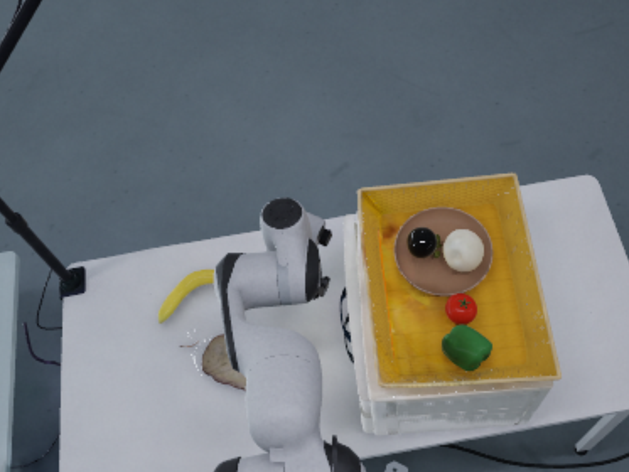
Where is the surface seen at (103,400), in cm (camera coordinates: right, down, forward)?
(-49.1, 38.3, 182.7)

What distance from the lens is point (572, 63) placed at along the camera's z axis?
3063 mm

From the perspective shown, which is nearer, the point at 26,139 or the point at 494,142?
the point at 494,142

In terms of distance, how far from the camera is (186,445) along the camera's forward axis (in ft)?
5.780

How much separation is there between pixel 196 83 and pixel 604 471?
6.897 feet

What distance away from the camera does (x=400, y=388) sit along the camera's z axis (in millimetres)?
1457

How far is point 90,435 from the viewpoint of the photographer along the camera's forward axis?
179.3 cm

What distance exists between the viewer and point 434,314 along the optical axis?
1504 millimetres

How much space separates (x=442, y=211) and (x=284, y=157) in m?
1.470

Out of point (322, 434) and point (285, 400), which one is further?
point (322, 434)

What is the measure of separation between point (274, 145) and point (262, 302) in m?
1.761

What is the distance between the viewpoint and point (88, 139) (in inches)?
122.03

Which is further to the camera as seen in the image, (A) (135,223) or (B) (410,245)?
(A) (135,223)

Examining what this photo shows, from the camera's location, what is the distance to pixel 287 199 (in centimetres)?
132.7

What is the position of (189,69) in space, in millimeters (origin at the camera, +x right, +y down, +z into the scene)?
(-520, -695, 3216)

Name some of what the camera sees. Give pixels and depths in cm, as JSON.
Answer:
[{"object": "green vegetable", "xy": [467, 348], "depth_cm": 140.5}, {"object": "yellow banana", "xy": [193, 277], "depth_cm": 191.1}]

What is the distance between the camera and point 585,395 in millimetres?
1728

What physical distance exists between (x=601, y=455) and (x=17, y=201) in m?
2.272
